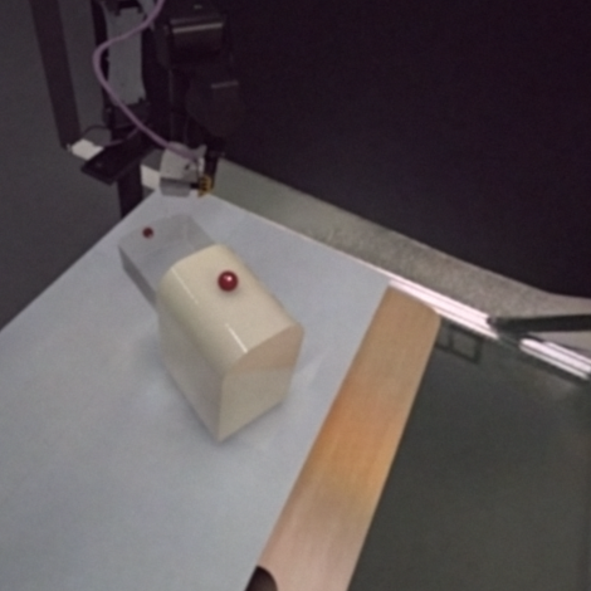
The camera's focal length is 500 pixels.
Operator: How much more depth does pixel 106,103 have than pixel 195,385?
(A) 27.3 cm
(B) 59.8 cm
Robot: A
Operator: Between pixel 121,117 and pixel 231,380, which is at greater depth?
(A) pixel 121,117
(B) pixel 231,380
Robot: A
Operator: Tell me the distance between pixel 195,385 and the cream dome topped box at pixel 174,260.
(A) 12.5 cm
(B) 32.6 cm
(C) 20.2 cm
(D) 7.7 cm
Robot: C
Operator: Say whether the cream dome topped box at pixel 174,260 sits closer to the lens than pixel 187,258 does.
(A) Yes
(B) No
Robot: B
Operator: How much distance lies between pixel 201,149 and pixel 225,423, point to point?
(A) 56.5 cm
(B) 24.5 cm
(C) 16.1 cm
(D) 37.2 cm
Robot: D
